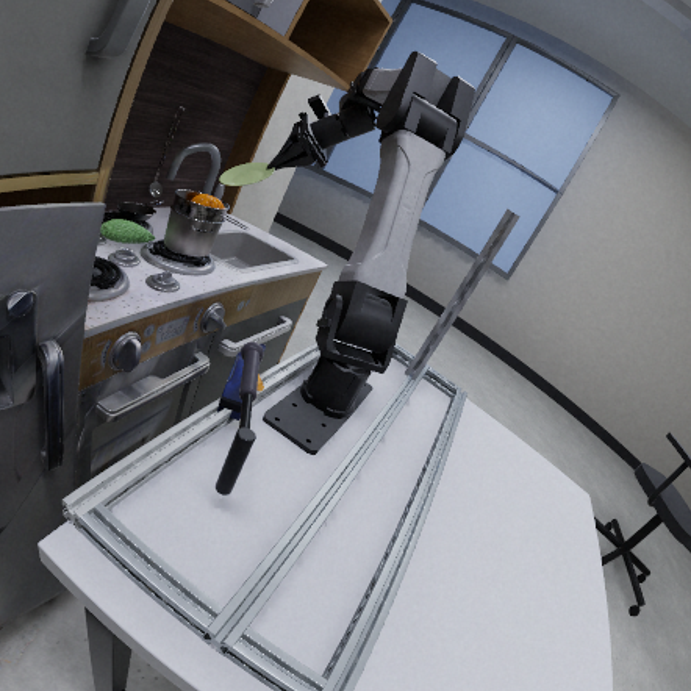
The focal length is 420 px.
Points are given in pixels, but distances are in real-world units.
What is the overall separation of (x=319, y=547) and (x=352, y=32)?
3.417ft

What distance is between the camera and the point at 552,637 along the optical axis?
338mm

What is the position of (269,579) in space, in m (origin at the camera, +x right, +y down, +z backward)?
(-0.052, 0.160, -0.256)

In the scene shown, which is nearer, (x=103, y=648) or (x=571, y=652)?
(x=103, y=648)

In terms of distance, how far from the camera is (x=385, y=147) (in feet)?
1.563

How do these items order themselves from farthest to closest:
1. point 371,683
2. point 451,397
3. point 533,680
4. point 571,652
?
point 451,397, point 571,652, point 533,680, point 371,683

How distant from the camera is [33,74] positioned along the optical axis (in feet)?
0.671

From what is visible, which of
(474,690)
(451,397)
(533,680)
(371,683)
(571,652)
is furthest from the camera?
(451,397)

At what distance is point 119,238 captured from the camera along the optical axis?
615mm

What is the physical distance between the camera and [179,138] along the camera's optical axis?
32.08 inches

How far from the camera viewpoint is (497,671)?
0.903ft

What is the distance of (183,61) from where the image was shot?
0.685 metres

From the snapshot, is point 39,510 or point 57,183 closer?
point 57,183

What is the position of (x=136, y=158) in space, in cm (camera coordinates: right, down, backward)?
(-40.7, -40.6, -74.3)

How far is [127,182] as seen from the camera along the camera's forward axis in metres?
0.757

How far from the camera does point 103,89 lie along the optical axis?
270mm

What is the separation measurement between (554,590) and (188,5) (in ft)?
3.000

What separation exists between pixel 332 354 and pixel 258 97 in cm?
83.0

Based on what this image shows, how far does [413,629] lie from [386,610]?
44 mm

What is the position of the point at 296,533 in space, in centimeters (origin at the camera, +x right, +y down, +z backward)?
(-3.8, 14.5, -30.2)

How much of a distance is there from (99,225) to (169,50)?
0.585 meters

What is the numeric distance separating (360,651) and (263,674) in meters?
0.075

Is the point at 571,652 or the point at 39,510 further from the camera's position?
the point at 39,510
